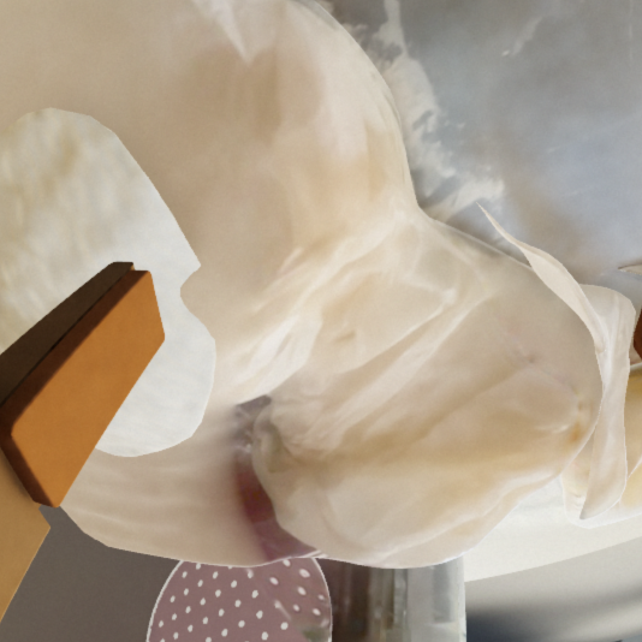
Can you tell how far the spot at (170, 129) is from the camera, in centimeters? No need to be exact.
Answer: Approximately 17 cm
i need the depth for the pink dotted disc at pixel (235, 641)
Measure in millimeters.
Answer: Approximately 494 mm
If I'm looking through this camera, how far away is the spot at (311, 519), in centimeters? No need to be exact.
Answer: Approximately 38 cm
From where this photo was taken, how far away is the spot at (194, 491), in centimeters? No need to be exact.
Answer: Approximately 34 cm
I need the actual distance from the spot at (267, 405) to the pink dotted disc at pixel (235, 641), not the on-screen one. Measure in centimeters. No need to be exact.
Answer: Approximately 40 cm
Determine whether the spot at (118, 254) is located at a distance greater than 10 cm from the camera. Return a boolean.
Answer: True
